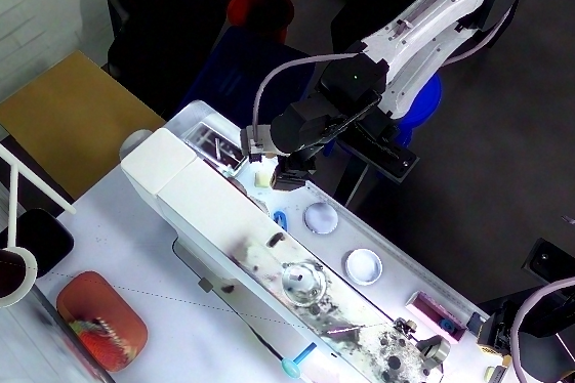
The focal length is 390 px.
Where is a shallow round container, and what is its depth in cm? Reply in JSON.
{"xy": [368, 266], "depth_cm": 76.5}
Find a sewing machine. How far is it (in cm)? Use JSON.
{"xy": [322, 308], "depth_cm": 51.8}
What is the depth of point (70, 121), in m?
1.127
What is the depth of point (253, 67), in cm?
150.0
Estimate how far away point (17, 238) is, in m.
0.716
